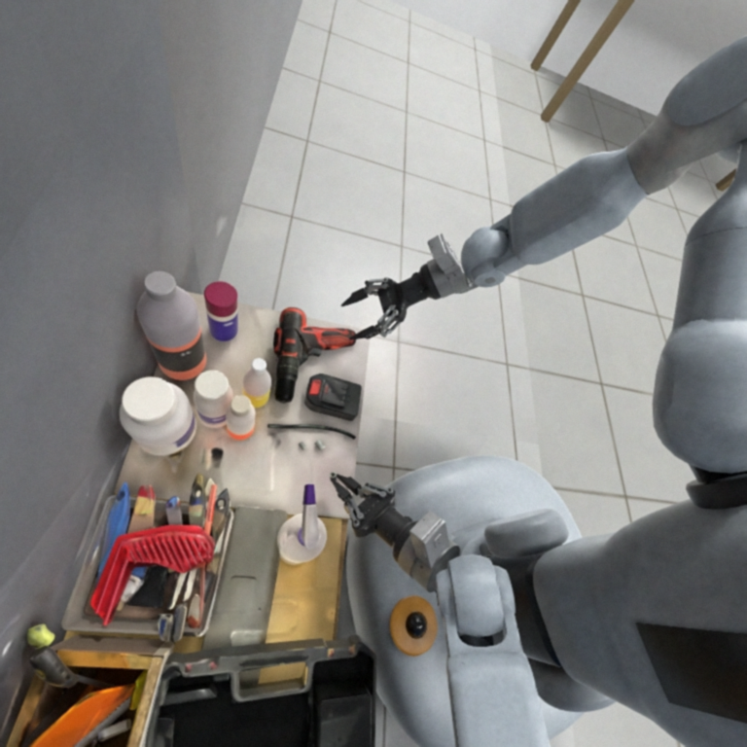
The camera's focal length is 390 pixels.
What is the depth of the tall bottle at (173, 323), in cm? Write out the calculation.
Physical size ≈ 8.7 cm
Endpoints: (146, 336), (198, 313)
Apparent size = √((198 − 146)² + (336 − 313)²) = 57 px
Depth = focal length × physical size ÷ apparent size = 390 × 8.7 ÷ 57 = 59.5 cm
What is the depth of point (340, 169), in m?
1.558
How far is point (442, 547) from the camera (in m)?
0.532
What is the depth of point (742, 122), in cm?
40.4
